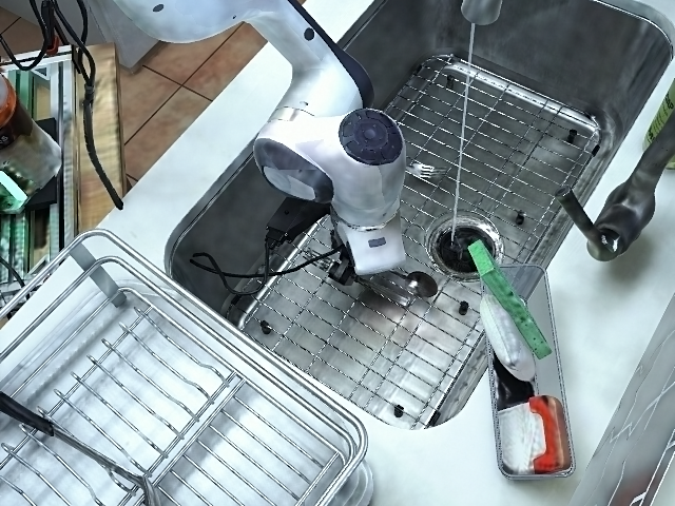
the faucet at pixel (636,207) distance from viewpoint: 785 millimetres
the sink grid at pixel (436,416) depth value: 982 millimetres
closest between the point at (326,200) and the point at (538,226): The point at (326,200)
